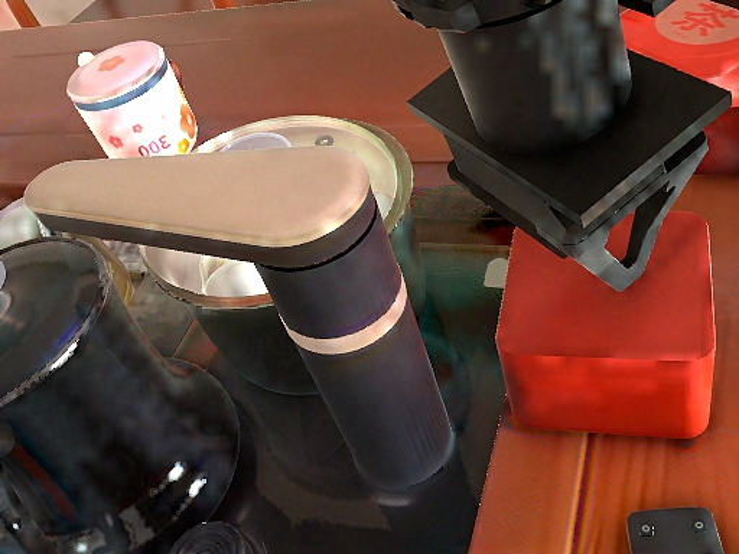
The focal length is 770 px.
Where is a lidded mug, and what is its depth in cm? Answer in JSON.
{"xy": [142, 133], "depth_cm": 60.0}
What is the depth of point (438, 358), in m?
0.466
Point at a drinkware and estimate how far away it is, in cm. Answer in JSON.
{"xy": [117, 64], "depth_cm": 59.5}
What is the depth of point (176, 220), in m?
0.304
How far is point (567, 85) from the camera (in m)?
0.242
